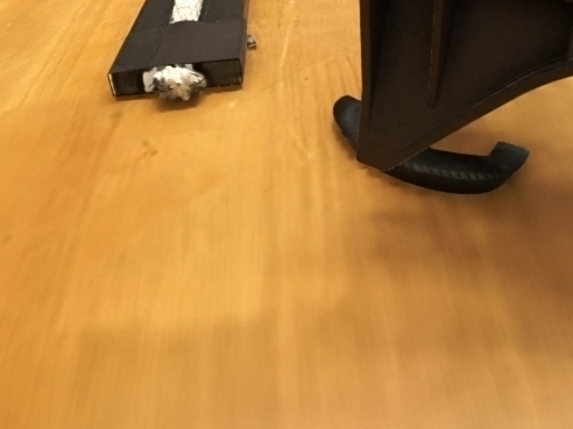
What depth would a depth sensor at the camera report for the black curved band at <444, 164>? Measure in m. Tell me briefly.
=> 0.208 m.
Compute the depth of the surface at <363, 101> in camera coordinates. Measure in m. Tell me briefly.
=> Depth: 0.184 m.
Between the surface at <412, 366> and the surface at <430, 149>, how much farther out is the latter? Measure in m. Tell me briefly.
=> Something like 0.053 m.
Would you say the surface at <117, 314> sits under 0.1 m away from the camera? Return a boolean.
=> false
